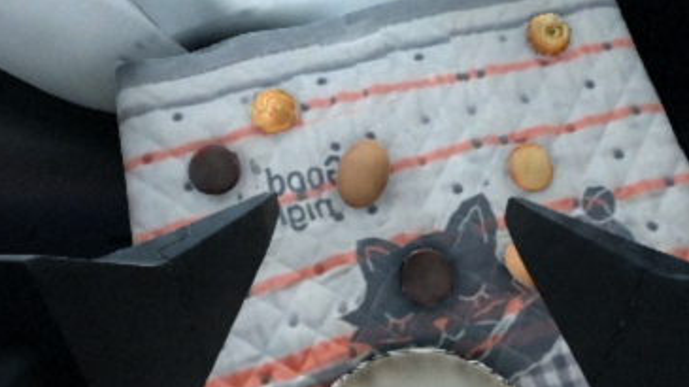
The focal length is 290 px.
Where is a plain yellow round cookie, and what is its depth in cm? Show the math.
Pixel: (537, 168)
Edges: (531, 143), (531, 192)
Span in pixels = 192 - 143 = 49 px
True span ≈ 4.3 cm
Distance = focal length · true span / span in pixels = 290 · 4.3 / 49 = 25.4 cm
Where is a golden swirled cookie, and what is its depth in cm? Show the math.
Pixel: (557, 36)
Edges: (532, 19), (564, 51)
Span in pixels = √((564 - 532)² + (51 - 19)²) = 45 px
True span ≈ 4.3 cm
Distance = focal length · true span / span in pixels = 290 · 4.3 / 45 = 27.7 cm
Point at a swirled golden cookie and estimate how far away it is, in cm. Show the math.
Pixel: (274, 108)
Edges: (249, 111), (295, 111)
Span in pixels = 295 - 249 = 46 px
True span ≈ 4.2 cm
Distance = focal length · true span / span in pixels = 290 · 4.2 / 46 = 26.5 cm
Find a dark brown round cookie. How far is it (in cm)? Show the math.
Pixel: (218, 172)
Edges: (189, 169), (241, 169)
Span in pixels = 241 - 189 = 52 px
True span ≈ 4.7 cm
Distance = focal length · true span / span in pixels = 290 · 4.7 / 52 = 26.2 cm
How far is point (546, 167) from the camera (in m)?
0.257
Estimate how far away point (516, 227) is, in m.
0.103
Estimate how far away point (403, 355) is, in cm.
22.8
